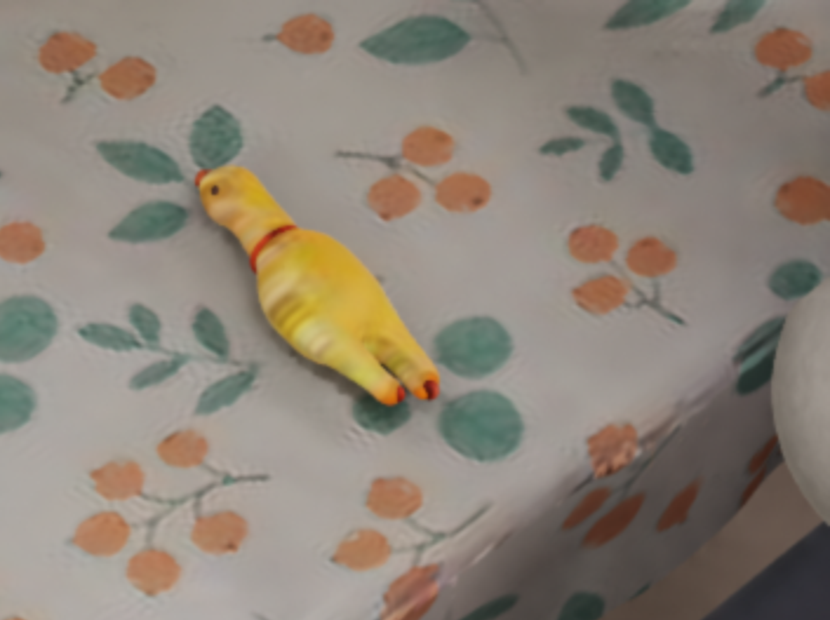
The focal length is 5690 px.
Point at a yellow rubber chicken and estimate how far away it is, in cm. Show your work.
Location: (323, 311)
Edges: (273, 328), (349, 251)
Apparent span = sqrt((349 - 273)^2 + (328 - 251)^2) = 108 px
Actual span ≈ 4.3 cm
Depth = focal length * actual span / apparent span = 5690 * 4.3 / 108 = 226.5 cm
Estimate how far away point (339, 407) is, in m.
2.236
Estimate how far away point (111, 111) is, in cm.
233.1
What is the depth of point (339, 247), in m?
2.240
